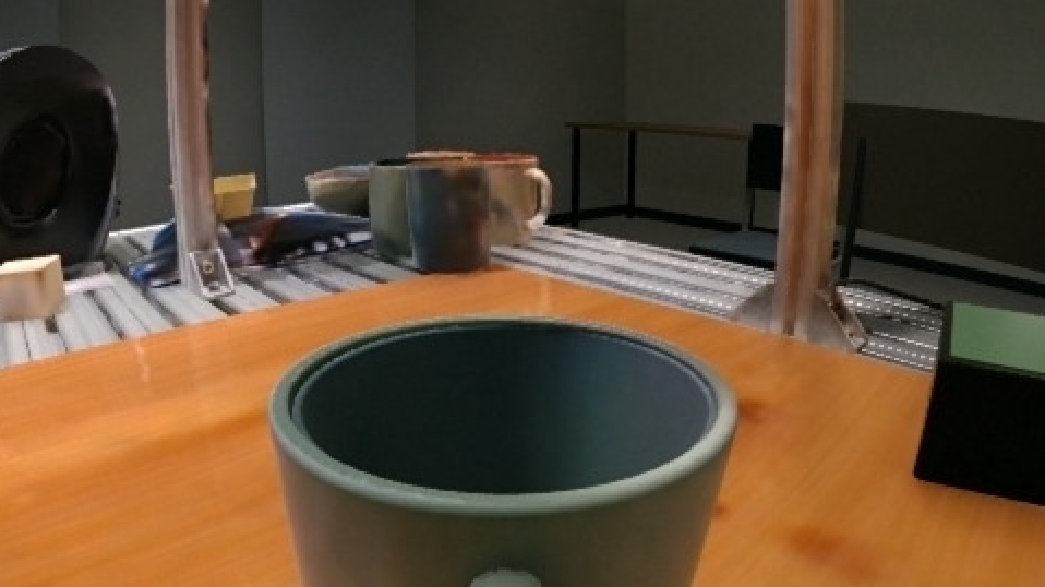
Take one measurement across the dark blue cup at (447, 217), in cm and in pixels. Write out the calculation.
Physical size ~ 7.1 cm
Edges: (408, 217), (490, 217)
Size in pixels = 490 - 408 = 82 px
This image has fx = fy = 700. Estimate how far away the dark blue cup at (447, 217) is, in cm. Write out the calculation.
Depth = focal length * physical size / size in pixels = 700 * 7.1 / 82 = 60.6 cm
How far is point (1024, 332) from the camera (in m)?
0.269
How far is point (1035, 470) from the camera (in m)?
0.225
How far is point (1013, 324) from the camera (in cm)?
28.2
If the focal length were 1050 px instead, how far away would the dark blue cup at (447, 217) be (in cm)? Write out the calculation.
Depth = focal length * physical size / size in pixels = 1050 * 7.1 / 82 = 90.9 cm
